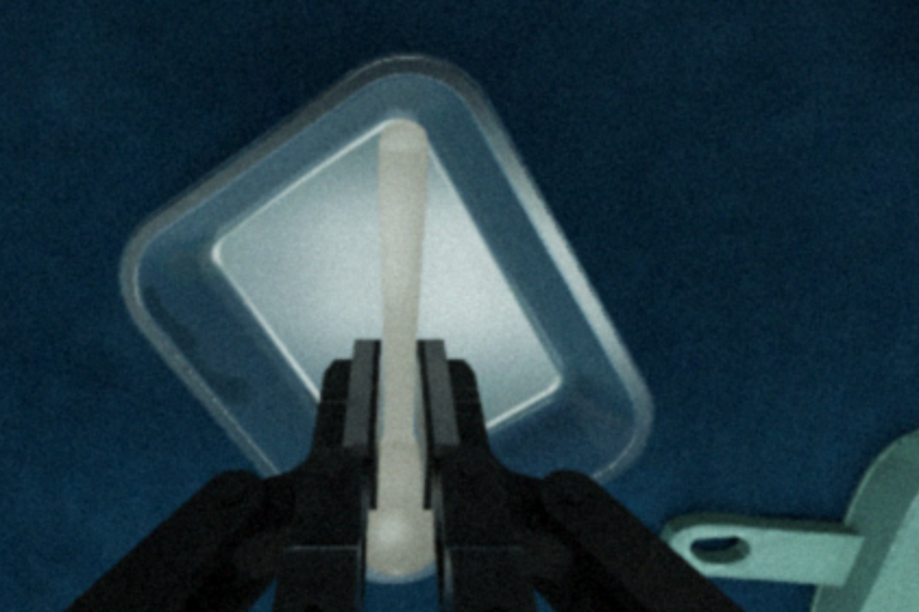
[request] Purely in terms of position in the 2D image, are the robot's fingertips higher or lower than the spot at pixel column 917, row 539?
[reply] higher
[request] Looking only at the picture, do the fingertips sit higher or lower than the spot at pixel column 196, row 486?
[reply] higher
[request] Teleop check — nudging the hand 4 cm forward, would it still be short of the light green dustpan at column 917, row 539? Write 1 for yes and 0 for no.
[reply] 0
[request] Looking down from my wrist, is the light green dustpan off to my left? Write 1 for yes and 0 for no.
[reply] 0
